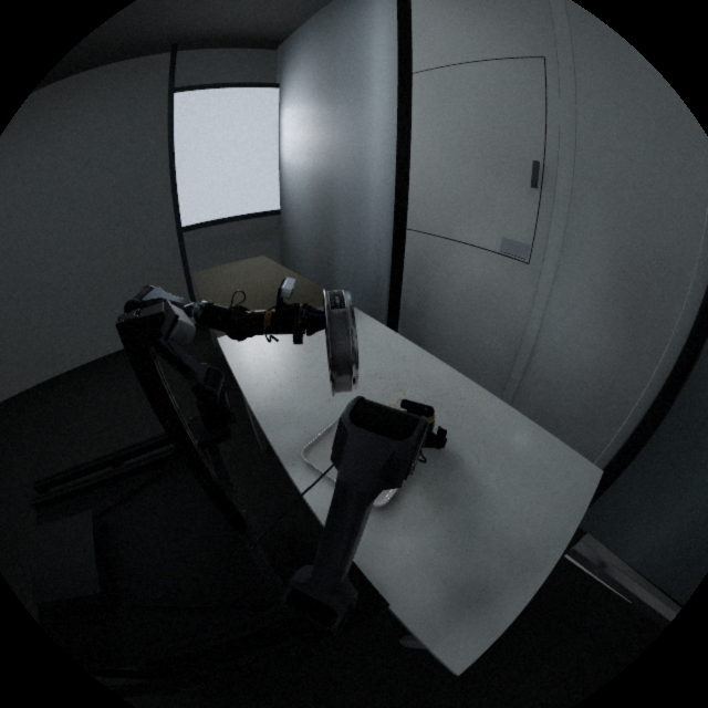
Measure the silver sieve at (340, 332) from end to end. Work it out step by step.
Real size ≈ 18.3 cm
Edges: (337, 290), (346, 391)
Size in the image = √((346 - 337)² + (391 - 290)²) = 101 px
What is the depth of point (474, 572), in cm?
43.1
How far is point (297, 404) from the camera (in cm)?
86.6
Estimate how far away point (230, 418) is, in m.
0.767
